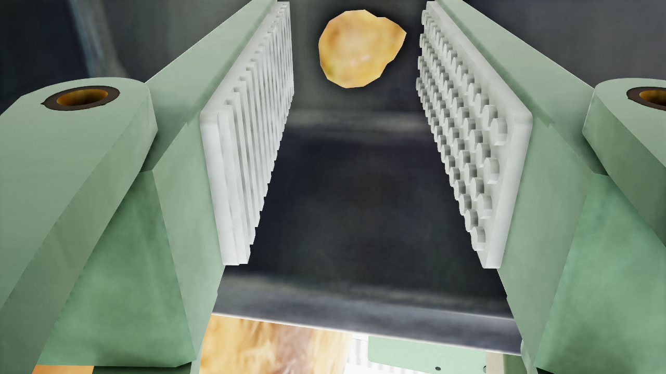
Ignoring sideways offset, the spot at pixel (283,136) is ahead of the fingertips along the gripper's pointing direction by 17 mm.
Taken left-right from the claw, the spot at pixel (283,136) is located 21 mm to the left.
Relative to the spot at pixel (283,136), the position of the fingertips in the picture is higher.
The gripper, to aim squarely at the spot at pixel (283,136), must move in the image down.
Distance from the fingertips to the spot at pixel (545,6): 48 mm.
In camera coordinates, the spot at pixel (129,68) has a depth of 152 mm.
